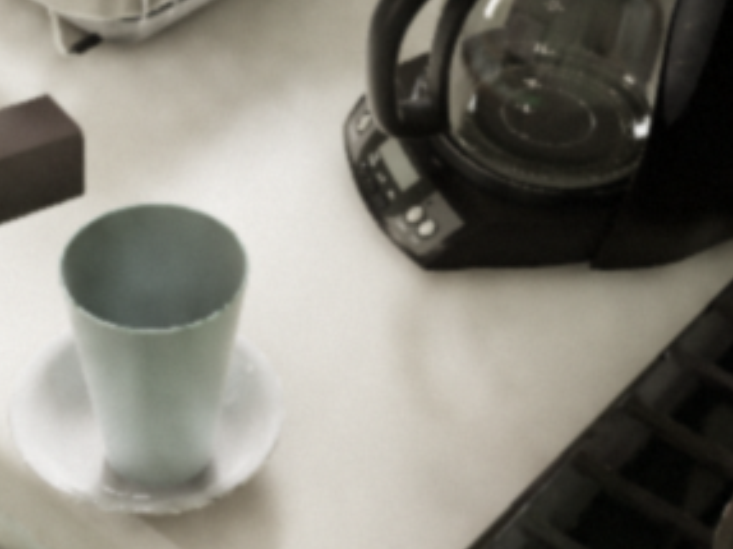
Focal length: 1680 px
**Question:** When you look at this picture and think about how far things are from the camera, which would you say is nearer, pixel (111, 187) or the grey-green cup located at (172, 371)?
**Answer:** the grey-green cup located at (172, 371)

**Question:** How far is pixel (105, 458) from me, looking through this camera, in inches?
**Answer:** around 34.0in

**Question:** What's the distance from my viewpoint to pixel (29, 366), in inches?
**Answer:** around 33.9in

**Question:** Assess if pixel (425, 70) is at a larger distance from the camera than pixel (238, 376). Answer yes or no.
**Answer:** yes

